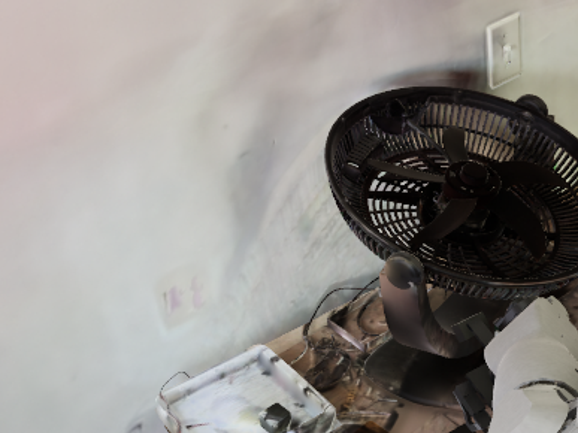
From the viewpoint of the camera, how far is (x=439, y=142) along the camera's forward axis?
7.741 ft

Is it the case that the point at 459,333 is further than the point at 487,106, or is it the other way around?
the point at 487,106

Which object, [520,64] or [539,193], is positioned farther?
[520,64]

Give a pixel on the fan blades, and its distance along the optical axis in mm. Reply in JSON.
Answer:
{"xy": [460, 215], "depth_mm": 2137}

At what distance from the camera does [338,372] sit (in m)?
2.276

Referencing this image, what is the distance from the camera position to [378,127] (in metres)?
2.325

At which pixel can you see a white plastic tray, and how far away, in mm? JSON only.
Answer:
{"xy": [229, 421], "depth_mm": 2225}

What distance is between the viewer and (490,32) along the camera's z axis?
241.0 cm

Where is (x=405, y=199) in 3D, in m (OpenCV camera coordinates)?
(0.181, -0.027, 2.249)

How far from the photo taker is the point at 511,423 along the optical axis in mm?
1386

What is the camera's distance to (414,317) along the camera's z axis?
205.3 cm

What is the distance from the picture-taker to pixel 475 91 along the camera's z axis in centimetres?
236.6

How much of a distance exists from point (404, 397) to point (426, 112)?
47.4 cm

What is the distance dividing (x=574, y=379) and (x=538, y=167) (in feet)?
2.602

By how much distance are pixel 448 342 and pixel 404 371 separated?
124 millimetres

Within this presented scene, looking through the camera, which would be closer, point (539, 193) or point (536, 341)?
point (536, 341)

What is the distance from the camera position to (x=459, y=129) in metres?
2.334

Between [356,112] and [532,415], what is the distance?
3.217 ft

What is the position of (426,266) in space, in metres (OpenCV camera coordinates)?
(0.192, 0.070, 2.024)
